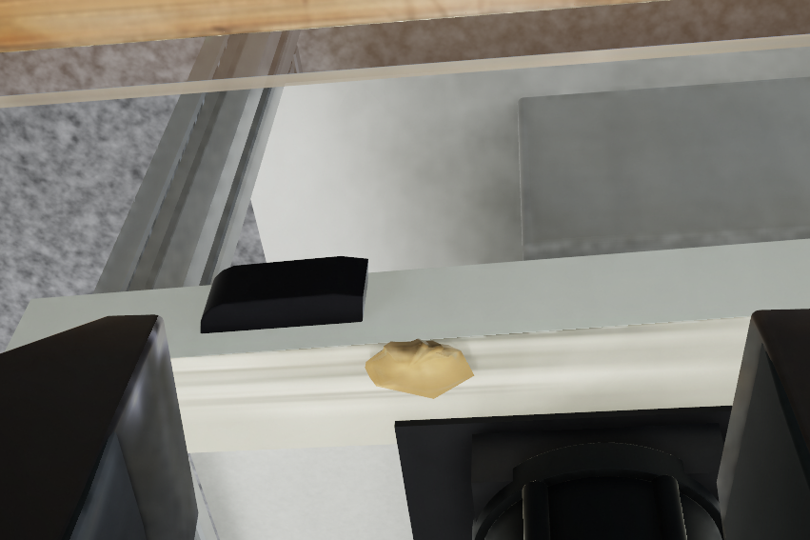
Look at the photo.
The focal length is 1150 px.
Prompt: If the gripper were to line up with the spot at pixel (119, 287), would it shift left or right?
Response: Left

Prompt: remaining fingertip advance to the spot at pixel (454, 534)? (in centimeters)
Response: About 21.8 centimeters

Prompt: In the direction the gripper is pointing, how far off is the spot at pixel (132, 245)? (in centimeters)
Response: About 34.3 centimeters

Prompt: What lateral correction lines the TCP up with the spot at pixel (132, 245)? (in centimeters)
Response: Left by 14.7 centimeters

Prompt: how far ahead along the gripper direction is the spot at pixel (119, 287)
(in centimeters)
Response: About 31.3 centimeters

